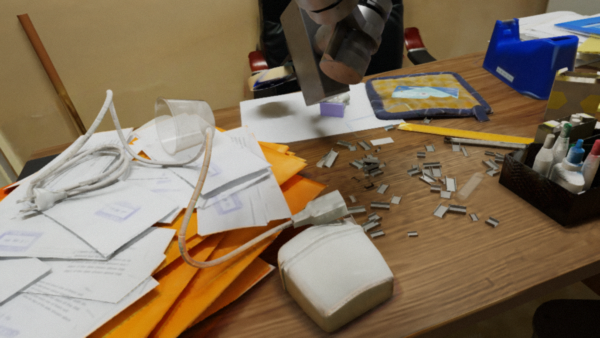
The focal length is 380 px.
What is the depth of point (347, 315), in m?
0.347
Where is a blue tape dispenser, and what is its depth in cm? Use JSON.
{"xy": [537, 80], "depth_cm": 68.3}
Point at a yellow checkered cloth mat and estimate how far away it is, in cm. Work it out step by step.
Location: (468, 103)
Edge pixels: (367, 94), (482, 97)
Apparent span = √((482 − 367)² + (97 − 94)²) = 115 px
Actual span ≈ 21.5 cm
Depth = focal length × actual span ÷ apparent span = 380 × 21.5 ÷ 115 = 71.0 cm
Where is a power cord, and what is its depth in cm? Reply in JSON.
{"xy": [323, 210], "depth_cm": 39.2}
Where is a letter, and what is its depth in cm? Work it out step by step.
Location: (262, 199)
Edge pixels: (197, 231), (281, 191)
Apparent span = √((281 − 197)² + (231 − 191)²) = 93 px
Actual span ≈ 10.5 cm
Depth = focal length × actual span ÷ apparent span = 380 × 10.5 ÷ 93 = 42.9 cm
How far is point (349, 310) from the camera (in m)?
0.345
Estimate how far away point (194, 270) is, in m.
0.363
